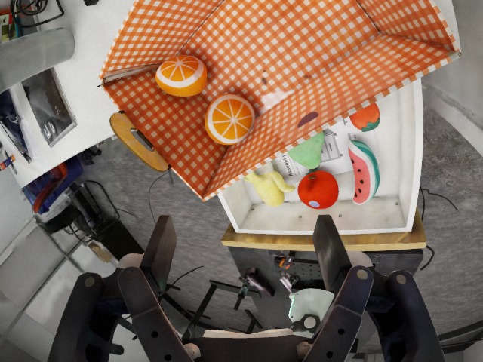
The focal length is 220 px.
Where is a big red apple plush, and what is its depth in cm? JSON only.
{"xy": [312, 193], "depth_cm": 40.2}
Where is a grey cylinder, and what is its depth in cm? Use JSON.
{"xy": [23, 63], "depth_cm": 19.9}
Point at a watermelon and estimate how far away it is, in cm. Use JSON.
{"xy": [371, 175], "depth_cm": 34.8}
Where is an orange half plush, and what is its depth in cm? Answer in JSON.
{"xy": [191, 77], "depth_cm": 20.8}
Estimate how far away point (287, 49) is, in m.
0.20
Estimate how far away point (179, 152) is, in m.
0.23
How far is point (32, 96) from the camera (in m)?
0.45
